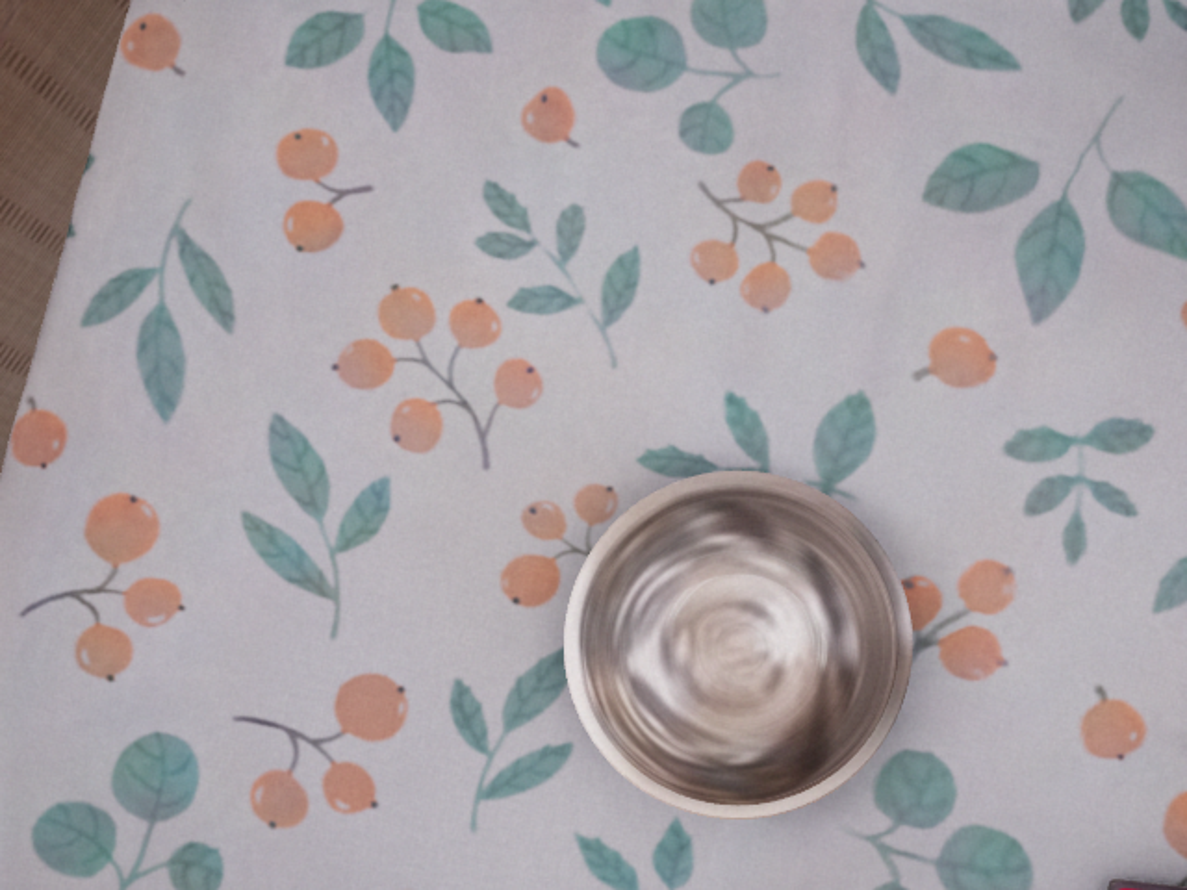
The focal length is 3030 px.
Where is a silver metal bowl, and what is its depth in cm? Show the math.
Pixel: (807, 636)
Edge pixels: (563, 645), (912, 645)
Size in pixels = 912 − 563 = 349 px
True size ≈ 13.1 cm
Distance = focal length × true size / size in pixels = 3030 × 13.1 / 349 = 113.7 cm
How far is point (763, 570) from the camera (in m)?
1.187
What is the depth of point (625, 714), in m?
1.166
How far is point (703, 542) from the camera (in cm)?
118.2
